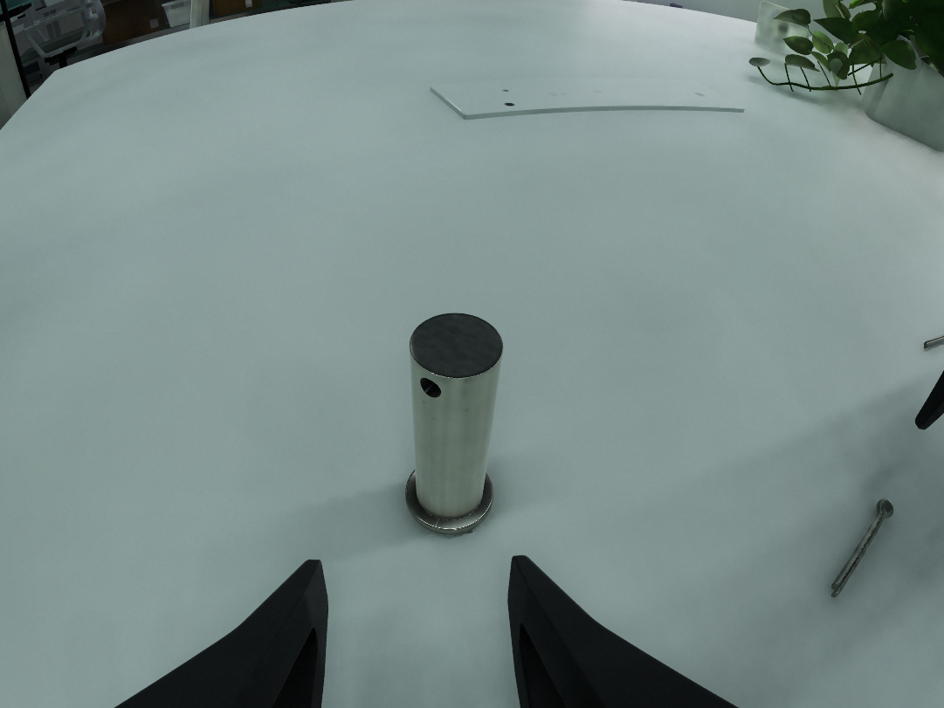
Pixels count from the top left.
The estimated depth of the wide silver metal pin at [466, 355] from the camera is 0.111 meters.
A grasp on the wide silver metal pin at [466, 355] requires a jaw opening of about 0.018 meters.
